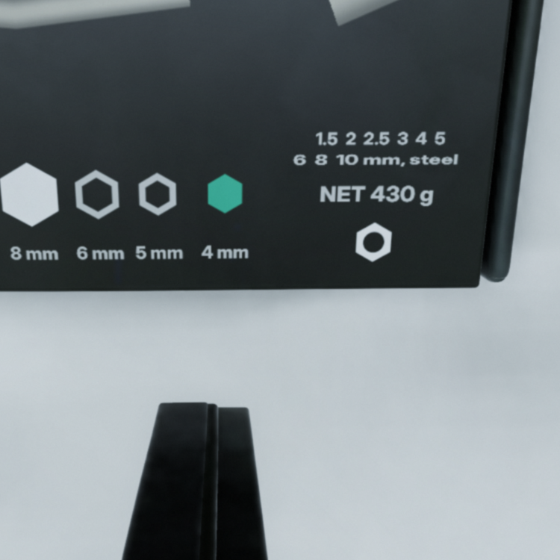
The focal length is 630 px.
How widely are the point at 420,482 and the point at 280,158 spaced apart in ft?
0.292

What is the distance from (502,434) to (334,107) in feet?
0.294

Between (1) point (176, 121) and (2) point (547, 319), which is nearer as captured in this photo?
(1) point (176, 121)

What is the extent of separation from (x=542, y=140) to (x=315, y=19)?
6.2 cm

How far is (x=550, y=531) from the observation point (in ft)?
0.497

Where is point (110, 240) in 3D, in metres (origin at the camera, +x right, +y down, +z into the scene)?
(-0.024, -0.006, 0.088)

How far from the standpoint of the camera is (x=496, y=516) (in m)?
0.149

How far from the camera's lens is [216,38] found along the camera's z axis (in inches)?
3.17

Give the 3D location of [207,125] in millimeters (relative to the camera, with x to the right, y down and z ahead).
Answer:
(-10, -21, 84)

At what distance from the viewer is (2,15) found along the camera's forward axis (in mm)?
76

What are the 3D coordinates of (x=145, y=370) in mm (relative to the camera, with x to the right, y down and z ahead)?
(-28, 19, 129)

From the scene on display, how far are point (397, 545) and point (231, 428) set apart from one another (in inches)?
3.74

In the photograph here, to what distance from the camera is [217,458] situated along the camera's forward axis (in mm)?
63

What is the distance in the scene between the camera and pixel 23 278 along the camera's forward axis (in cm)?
8.8

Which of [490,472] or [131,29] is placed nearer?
[131,29]

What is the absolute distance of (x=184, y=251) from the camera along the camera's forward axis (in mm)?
89

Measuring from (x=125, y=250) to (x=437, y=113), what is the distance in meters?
0.047

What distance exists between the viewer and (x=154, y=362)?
12.9cm

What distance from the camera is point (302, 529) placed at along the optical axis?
145 mm

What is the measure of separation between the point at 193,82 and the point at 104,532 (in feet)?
0.343
